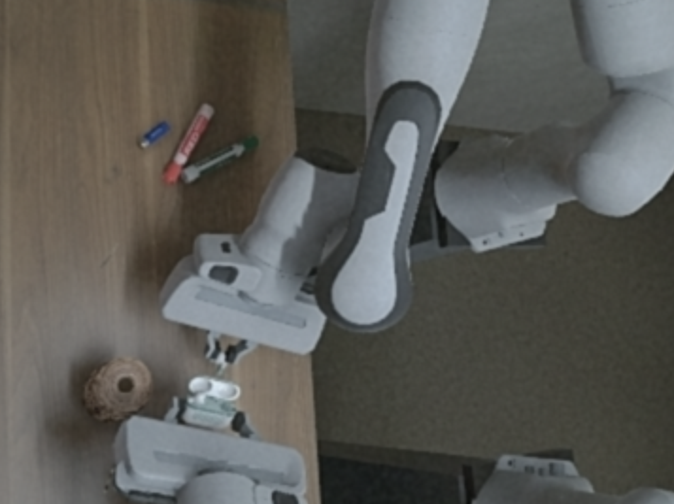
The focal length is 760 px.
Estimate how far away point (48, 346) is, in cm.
91.0
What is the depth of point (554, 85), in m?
2.114
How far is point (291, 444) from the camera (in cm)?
103.0
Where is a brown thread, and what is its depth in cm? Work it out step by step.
Pixel: (106, 404)
Opposite edges: (92, 414), (143, 364)
Apparent size = √((143 − 92)² + (414 − 364)²) = 71 px
Physical size ≈ 8.6 cm
Distance from the camera = focal length × physical size / apparent size = 760 × 8.6 / 71 = 92.1 cm
